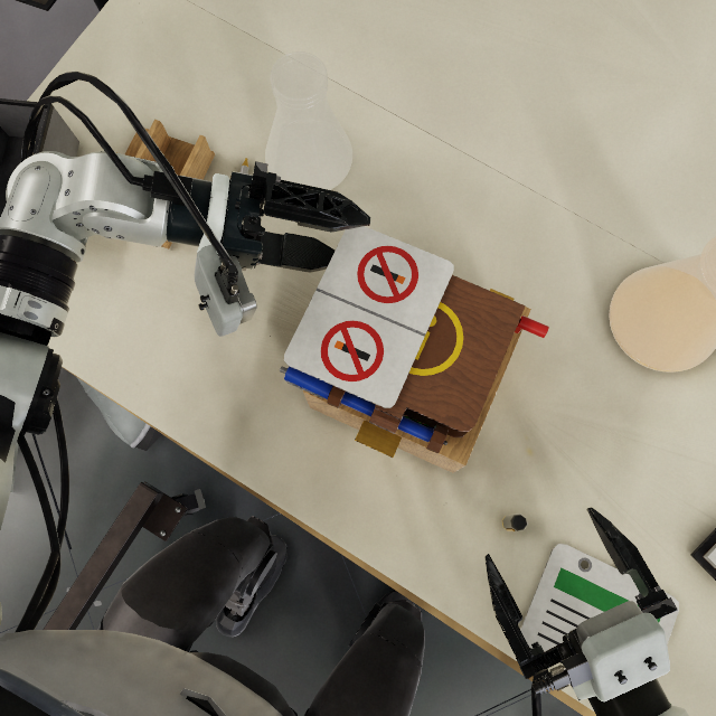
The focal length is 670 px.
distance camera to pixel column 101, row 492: 54.2 inches
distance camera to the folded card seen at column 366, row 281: 20.7 inches
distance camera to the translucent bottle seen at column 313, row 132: 23.8 inches
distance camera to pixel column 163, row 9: 28.8 inches
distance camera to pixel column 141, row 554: 53.0 inches
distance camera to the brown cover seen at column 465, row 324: 20.5 inches
